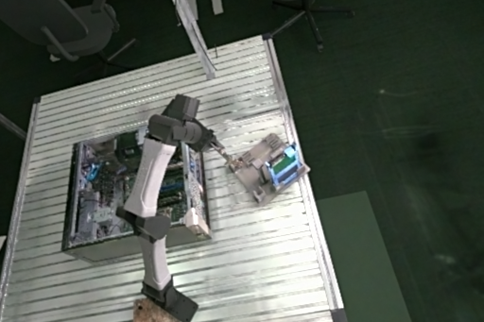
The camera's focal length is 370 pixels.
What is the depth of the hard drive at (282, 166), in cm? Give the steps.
True span: about 11.5 cm
Opposite edges: (271, 176), (298, 155)
Apparent span = sqrt((298 - 271)^2 + (176 - 155)^2) = 34 px
Distance from the camera = focal length * true span / apparent span = 370 * 11.5 / 34 = 125.1 cm
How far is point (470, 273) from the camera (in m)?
1.737
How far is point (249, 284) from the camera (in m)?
1.157
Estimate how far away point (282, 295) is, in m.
1.130
